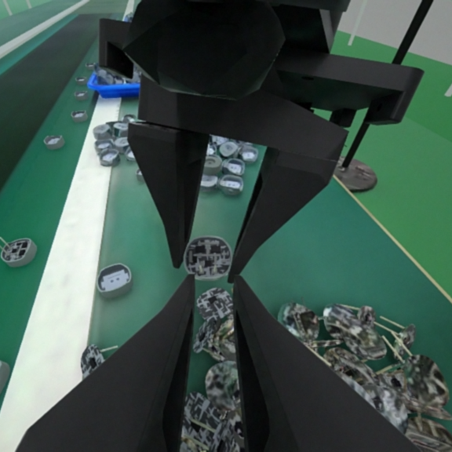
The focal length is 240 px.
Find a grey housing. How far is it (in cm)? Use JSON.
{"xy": [113, 282], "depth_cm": 20.5}
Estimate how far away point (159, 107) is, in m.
0.080
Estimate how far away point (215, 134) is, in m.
0.079
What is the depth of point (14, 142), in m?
0.402
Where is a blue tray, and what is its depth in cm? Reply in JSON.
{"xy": [129, 90], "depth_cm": 50.0}
